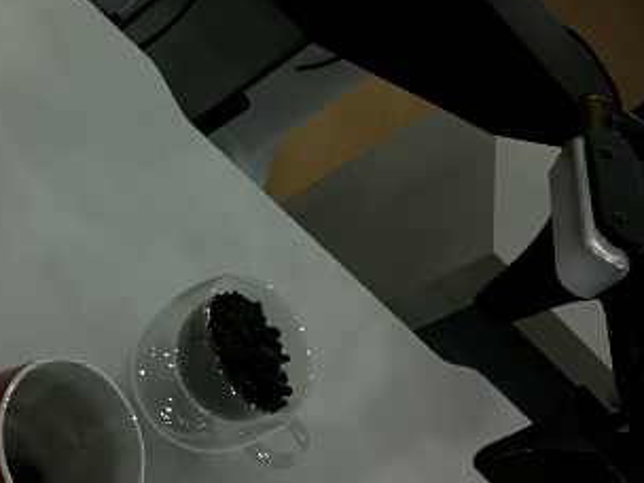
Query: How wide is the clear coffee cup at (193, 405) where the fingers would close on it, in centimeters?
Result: 10.8
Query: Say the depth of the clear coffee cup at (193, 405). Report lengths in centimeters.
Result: 53.7
